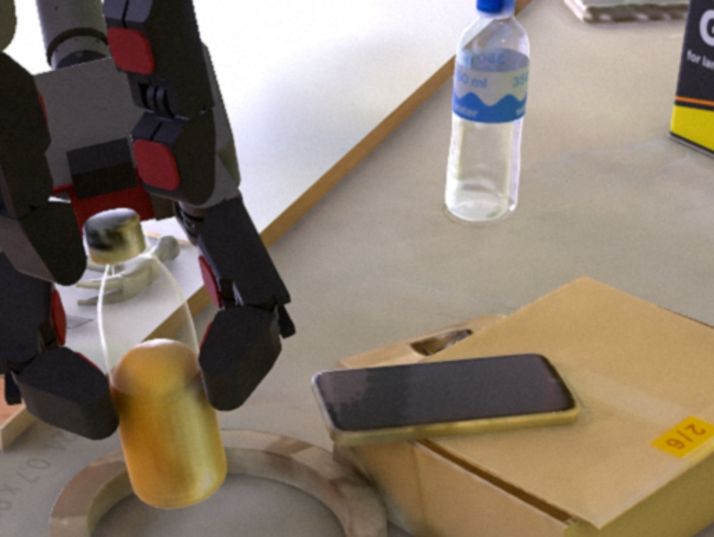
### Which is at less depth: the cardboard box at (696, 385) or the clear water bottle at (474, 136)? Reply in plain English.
Comparing the cardboard box at (696, 385) with the clear water bottle at (474, 136), the nearer to the camera is the cardboard box.

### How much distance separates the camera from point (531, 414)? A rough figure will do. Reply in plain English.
The distance between the lens and point (531, 414) is 42 inches.

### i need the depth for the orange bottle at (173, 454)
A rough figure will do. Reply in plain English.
In camera coordinates, the orange bottle at (173, 454) has a depth of 40 inches.

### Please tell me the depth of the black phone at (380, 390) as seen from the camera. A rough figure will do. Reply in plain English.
The z-distance from the camera to the black phone at (380, 390) is 43 inches.

